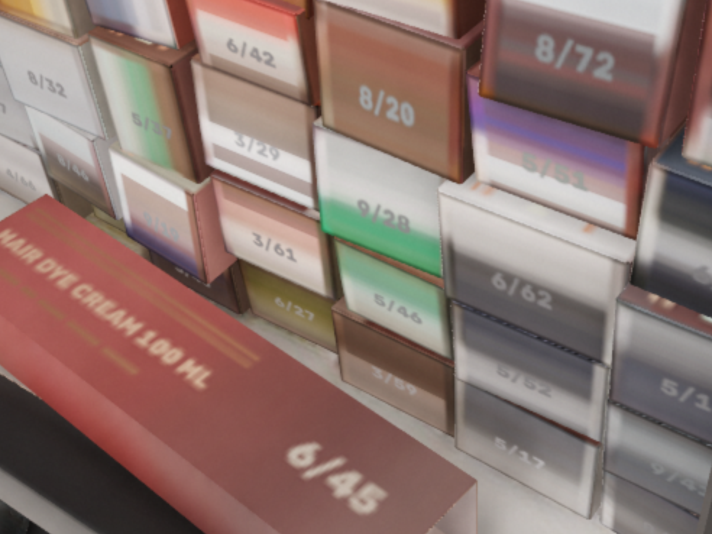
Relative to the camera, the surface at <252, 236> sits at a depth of 13.6 in.
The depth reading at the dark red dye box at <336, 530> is 11.1 in.
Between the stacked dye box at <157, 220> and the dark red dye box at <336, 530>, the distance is 5.1 in.
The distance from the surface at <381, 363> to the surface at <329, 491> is 2.4 in.
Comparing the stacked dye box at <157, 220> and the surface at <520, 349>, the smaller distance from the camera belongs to the surface at <520, 349>.
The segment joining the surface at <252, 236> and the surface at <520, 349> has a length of 3.8 in.
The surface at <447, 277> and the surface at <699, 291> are 2.9 in apart.
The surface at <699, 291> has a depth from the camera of 9.2 in.
